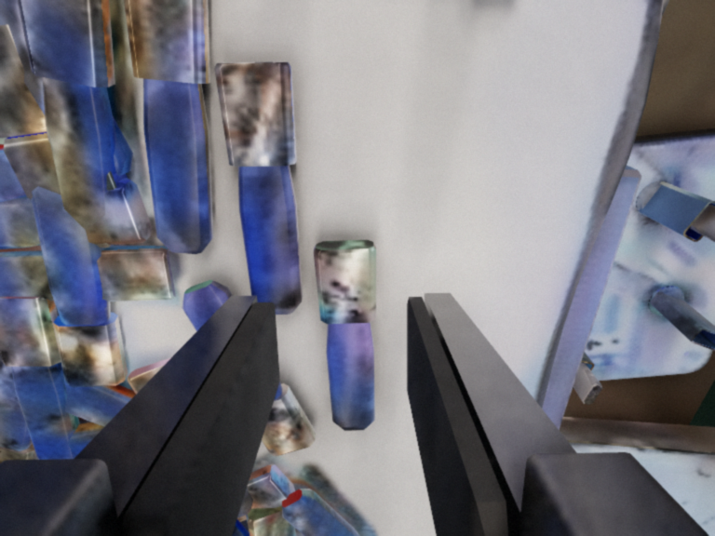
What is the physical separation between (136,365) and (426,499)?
0.093 m

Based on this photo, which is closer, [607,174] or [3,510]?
[3,510]

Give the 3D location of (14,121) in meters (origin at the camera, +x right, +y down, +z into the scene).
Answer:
(-0.064, -0.027, 0.084)

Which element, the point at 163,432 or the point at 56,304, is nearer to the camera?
the point at 163,432

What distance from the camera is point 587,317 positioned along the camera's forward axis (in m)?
0.129

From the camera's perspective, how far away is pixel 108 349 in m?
0.106

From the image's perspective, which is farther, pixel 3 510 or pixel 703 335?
pixel 703 335

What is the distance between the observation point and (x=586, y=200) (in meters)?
0.098

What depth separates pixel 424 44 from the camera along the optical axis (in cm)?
8.3

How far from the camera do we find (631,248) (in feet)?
0.810

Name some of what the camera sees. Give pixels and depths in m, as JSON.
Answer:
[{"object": "rectangular box", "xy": [640, 434], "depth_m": 0.310}]

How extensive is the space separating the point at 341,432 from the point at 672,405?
301 millimetres

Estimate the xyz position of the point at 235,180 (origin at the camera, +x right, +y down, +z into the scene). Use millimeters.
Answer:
(-26, -18, 94)

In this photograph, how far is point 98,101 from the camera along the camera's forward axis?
8.0 cm

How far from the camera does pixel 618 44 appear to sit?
8.4 centimetres

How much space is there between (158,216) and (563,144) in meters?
0.083

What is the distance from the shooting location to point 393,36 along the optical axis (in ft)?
0.271

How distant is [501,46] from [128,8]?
6.5cm
